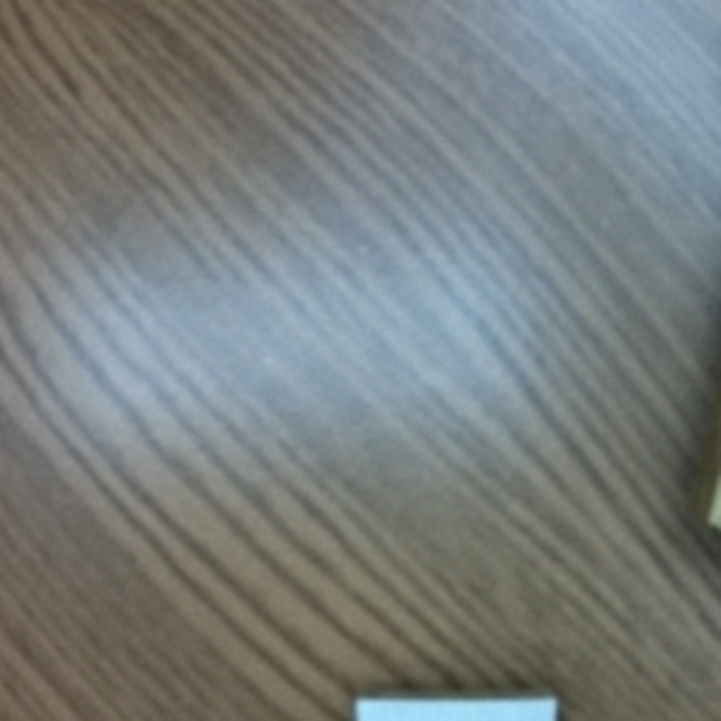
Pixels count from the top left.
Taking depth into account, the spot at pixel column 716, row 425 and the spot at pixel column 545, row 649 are 2.1 inches apart.
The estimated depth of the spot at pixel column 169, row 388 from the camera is 4.9 inches.
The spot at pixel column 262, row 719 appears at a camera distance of 4.7 inches.
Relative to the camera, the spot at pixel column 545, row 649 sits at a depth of 4.5 inches.
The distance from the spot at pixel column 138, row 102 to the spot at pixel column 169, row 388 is 2.3 inches.
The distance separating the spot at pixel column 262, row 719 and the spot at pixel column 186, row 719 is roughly 0.7 inches.
